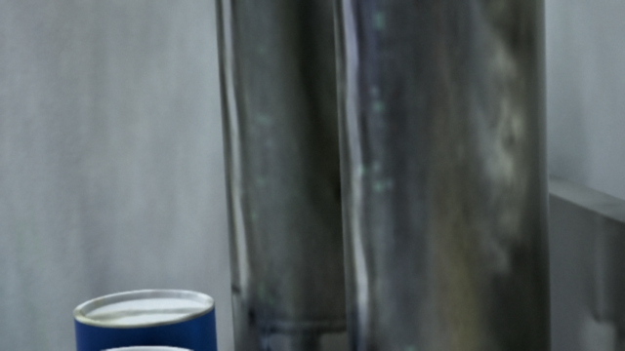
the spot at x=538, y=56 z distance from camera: 29.9 centimetres
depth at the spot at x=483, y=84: 28.9 centimetres
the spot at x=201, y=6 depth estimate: 48.4 centimetres
